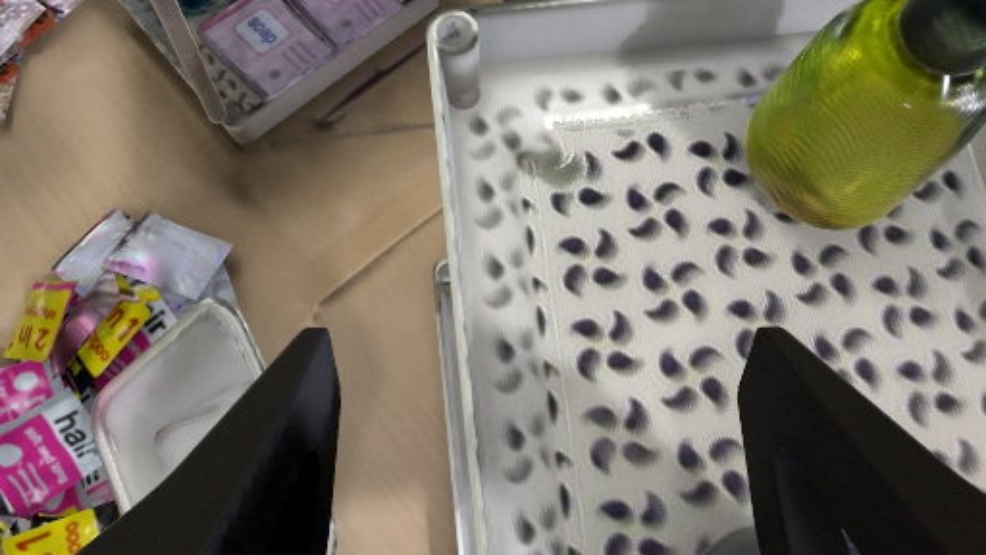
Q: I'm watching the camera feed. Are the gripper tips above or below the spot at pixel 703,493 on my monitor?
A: above
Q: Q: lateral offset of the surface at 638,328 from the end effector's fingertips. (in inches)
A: right 1.4 inches
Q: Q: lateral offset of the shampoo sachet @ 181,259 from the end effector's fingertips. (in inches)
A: left 7.2 inches
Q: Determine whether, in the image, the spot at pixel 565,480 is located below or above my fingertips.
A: below
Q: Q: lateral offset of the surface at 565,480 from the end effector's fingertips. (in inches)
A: right 0.5 inches
